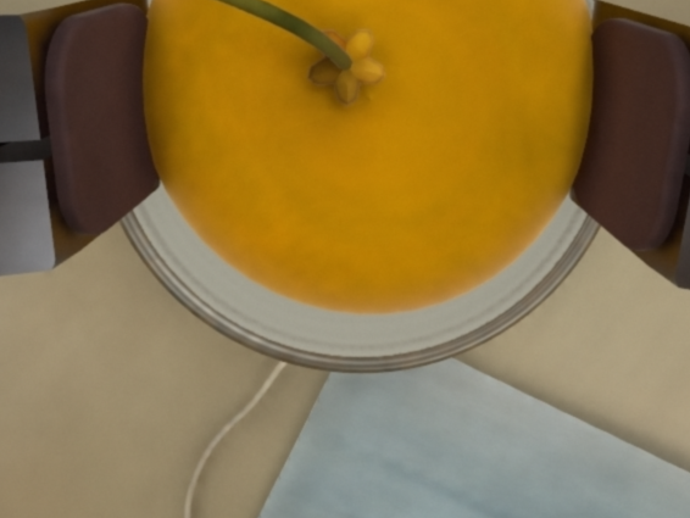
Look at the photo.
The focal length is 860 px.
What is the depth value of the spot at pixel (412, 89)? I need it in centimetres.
approximately 11.7 centimetres
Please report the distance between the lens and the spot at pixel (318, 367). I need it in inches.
approximately 7.4 inches
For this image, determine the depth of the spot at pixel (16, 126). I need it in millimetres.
approximately 107 millimetres
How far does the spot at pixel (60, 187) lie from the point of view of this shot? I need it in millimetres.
approximately 113 millimetres
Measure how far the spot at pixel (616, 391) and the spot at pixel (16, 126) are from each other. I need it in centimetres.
approximately 20.0 centimetres
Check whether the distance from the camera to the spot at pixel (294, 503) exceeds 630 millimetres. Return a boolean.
false
